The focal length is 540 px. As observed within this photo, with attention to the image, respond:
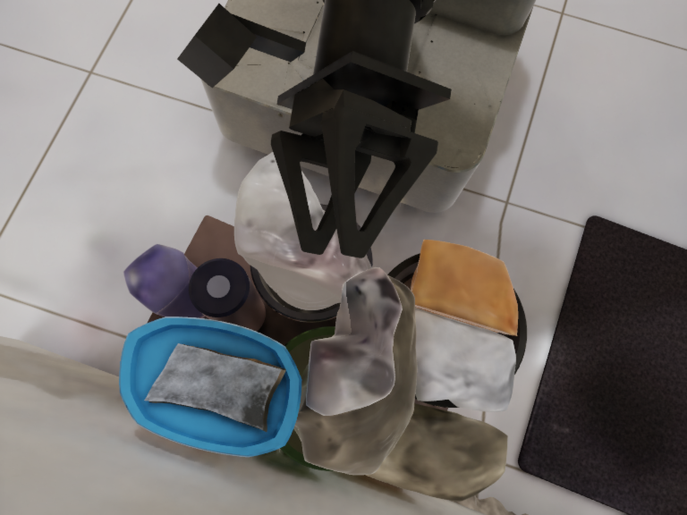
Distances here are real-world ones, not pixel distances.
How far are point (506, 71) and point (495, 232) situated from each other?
32.5 cm

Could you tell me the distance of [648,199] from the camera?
1141 mm

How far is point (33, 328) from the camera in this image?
3.352ft

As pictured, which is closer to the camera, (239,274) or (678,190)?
(239,274)

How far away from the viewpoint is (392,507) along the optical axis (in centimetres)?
61.4

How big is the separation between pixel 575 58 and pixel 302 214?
112.0cm

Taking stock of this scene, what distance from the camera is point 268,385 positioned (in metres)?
0.46

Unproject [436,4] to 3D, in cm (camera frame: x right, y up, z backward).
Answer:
(15.7, 43.1, -92.3)

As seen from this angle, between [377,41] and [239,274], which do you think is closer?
[377,41]

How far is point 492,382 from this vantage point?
610 mm

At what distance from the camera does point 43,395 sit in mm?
516

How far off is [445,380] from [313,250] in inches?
12.26

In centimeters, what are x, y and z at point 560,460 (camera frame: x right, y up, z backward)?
(39.4, -36.8, -98.5)

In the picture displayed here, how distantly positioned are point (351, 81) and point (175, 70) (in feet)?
3.28

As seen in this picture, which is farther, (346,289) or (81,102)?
(81,102)

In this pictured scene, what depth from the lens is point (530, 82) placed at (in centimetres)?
120.6

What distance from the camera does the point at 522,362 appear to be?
1040 millimetres
